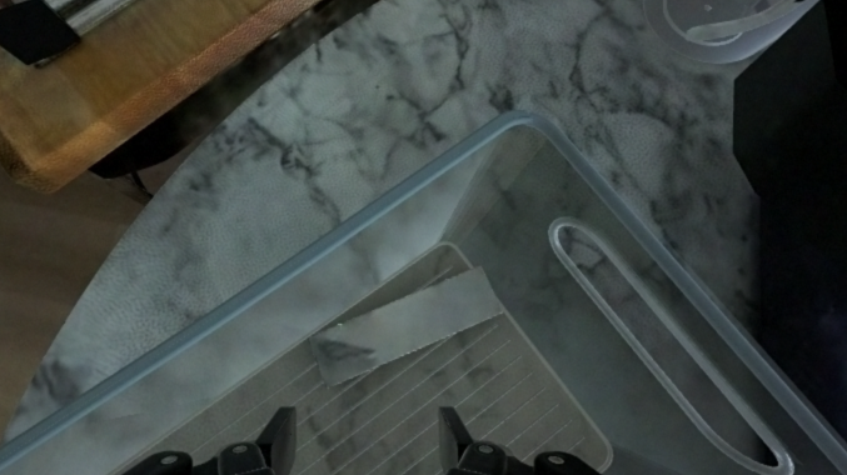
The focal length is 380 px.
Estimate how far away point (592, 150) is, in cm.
23.4
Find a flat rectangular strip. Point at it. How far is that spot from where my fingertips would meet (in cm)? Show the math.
Where the fingertips would meet: at (366, 425), depth ~ 16.4 cm
Flat rectangular strip: at (387, 341), depth ~ 18.9 cm
Ahead = object depth - fingertip depth = 18.9 - 16.4 = 2.5 cm
Right of the fingertips ~ 1.0 cm
Down from the fingertips ~ -2.9 cm
Distance = sqrt(ahead**2 + right**2 + down**2) = sqrt(2.5**2 + 1.0**2 + (-2.9)**2) = 4.0 cm
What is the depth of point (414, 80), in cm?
24.6
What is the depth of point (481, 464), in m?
0.106
